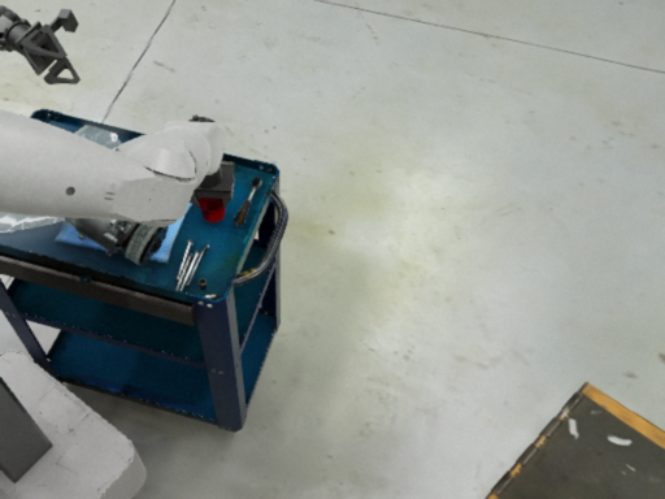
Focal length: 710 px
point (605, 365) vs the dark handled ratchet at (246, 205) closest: The dark handled ratchet at (246, 205)
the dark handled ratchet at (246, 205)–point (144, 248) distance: 0.3 m
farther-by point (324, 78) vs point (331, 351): 0.7 m
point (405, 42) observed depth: 3.2 m
